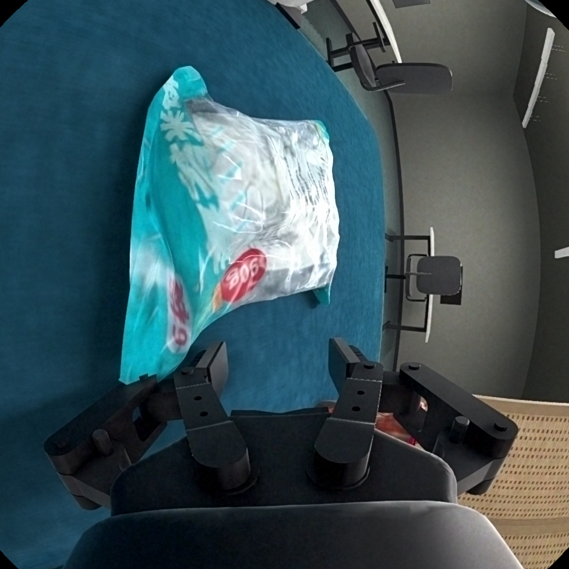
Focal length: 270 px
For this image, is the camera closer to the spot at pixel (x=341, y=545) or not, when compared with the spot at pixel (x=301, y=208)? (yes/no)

yes

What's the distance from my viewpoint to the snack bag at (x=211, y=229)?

109 mm

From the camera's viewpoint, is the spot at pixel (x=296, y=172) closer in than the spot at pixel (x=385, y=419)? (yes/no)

yes

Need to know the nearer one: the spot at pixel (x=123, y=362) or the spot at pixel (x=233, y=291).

the spot at pixel (x=123, y=362)

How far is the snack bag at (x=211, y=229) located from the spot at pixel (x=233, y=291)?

33 mm

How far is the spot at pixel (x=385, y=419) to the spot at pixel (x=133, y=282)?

243 mm

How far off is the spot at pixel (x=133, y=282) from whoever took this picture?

91 mm

